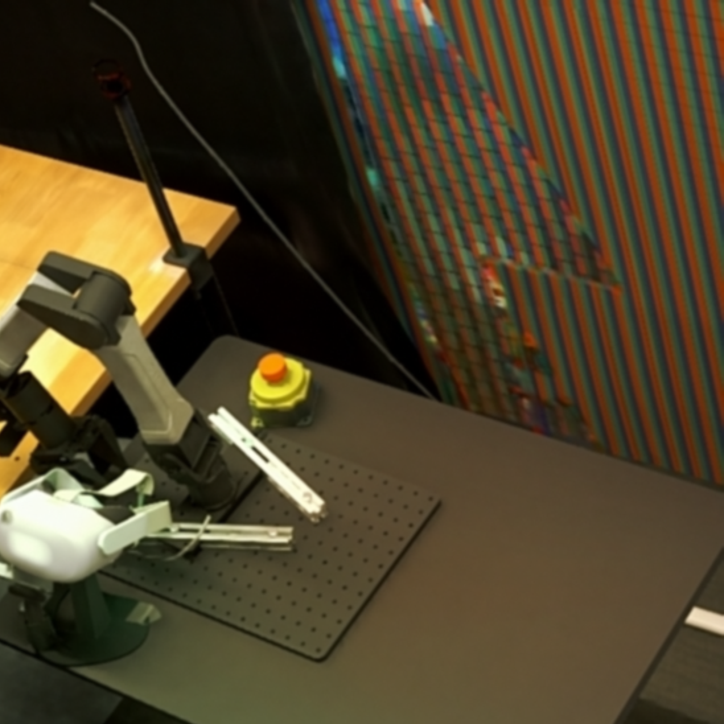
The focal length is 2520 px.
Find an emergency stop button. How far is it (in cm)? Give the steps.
Pixel: (280, 379)
Edges: (285, 358), (285, 427)
Span in the image = 427 - 358 = 69 px
True span ≈ 10.0 cm
Distance from the camera = focal length × true span / span in the image = 2520 × 10.0 / 69 = 365.2 cm
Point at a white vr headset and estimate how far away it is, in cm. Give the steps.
Pixel: (41, 538)
Edges: (5, 559), (149, 475)
Span in the image = √((149 - 5)² + (559 - 475)²) = 167 px
True span ≈ 23.7 cm
Distance from the camera = focal length × true span / span in the image = 2520 × 23.7 / 167 = 357.6 cm
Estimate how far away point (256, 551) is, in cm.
345.2
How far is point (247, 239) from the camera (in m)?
4.260
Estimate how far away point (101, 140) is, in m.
4.196
